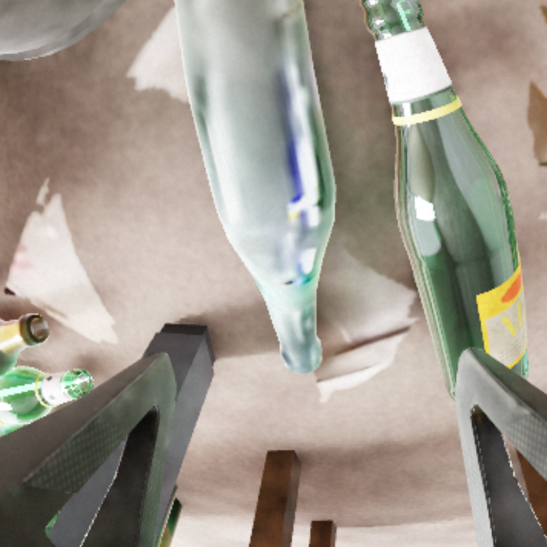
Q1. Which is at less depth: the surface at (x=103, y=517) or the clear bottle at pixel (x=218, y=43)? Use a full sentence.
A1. Between the surface at (x=103, y=517) and the clear bottle at pixel (x=218, y=43), the one more in the foreground is the surface at (x=103, y=517).

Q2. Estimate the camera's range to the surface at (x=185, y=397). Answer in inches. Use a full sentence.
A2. The z-distance from the camera to the surface at (x=185, y=397) is 10.4 inches.

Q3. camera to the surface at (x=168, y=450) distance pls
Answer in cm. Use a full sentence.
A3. The surface at (x=168, y=450) appears at a camera distance of 23.3 centimetres.

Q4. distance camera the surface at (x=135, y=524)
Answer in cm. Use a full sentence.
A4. From where the picture was taken, the surface at (x=135, y=524) is about 7.7 centimetres away.

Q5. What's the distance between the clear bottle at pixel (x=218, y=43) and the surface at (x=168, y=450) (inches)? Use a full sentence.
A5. A string stretched from the clear bottle at pixel (x=218, y=43) to the surface at (x=168, y=450) would measure 9.0 inches.

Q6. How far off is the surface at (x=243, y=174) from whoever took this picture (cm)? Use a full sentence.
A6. The distance from the camera to the surface at (x=243, y=174) is 18.4 centimetres.

